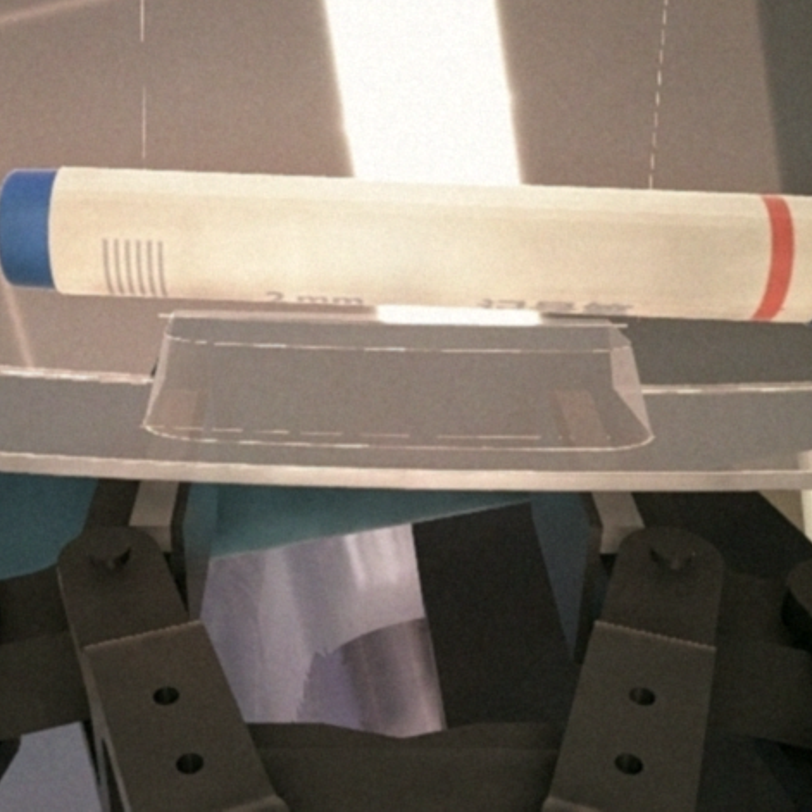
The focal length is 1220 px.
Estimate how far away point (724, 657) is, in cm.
13.9
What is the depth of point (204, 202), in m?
0.167
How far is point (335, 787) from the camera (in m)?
0.113
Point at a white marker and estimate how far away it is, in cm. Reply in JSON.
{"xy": [406, 243], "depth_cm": 16.6}
